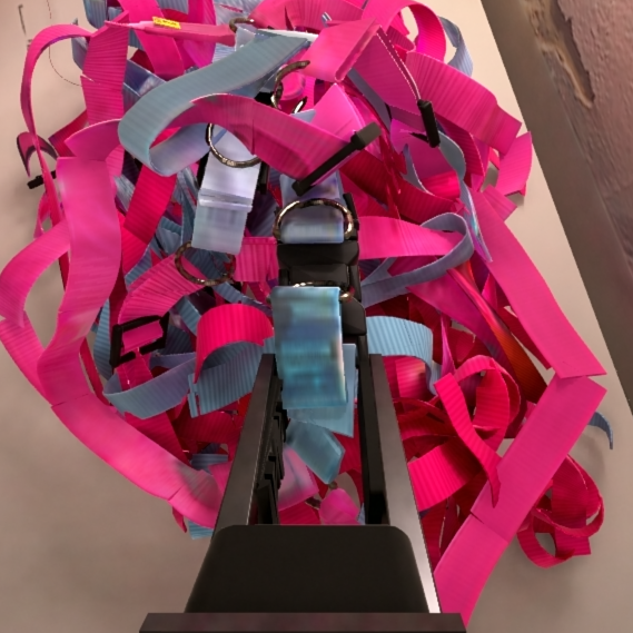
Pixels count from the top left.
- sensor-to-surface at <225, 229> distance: 19.3 centimeters
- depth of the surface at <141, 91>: 28.1 centimeters
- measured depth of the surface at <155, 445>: 23.4 centimeters
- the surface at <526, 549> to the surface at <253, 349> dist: 22.1 centimeters
